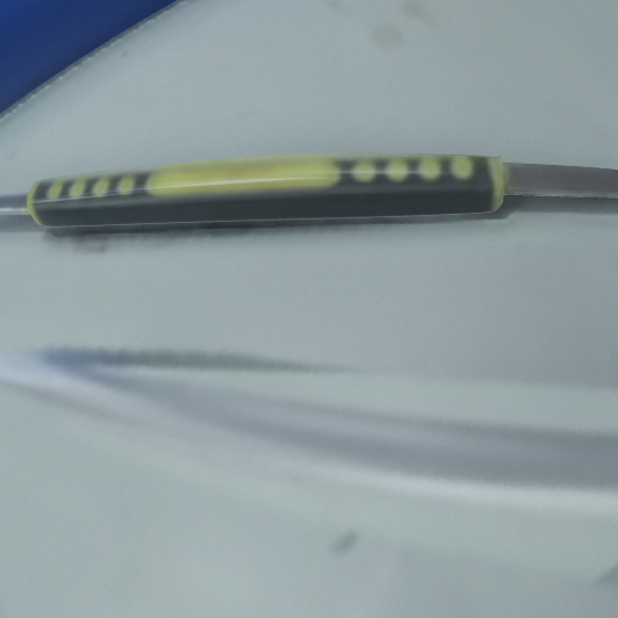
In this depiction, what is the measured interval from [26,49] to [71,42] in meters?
0.012

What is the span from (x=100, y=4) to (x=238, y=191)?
3.13 inches

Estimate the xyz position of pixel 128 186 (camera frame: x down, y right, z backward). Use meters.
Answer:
(-0.018, -0.028, -0.087)

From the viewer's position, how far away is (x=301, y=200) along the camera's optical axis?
8.4 cm

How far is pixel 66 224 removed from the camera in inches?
3.66

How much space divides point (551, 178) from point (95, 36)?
0.370 ft

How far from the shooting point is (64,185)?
9.0 centimetres

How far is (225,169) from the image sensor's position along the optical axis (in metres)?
0.085

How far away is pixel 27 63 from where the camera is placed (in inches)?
4.69

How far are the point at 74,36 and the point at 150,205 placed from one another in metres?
0.069

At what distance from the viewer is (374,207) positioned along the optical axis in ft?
0.273

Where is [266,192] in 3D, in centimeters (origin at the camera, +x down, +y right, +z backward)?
(-1.7, -0.6, -8.3)

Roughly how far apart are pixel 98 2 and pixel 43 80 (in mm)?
23

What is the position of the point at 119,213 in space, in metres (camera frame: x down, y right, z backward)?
(-0.014, -0.031, -0.089)

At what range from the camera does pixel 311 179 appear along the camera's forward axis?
8.2 cm

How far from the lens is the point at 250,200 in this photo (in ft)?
0.278

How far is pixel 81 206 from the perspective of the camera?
89 mm
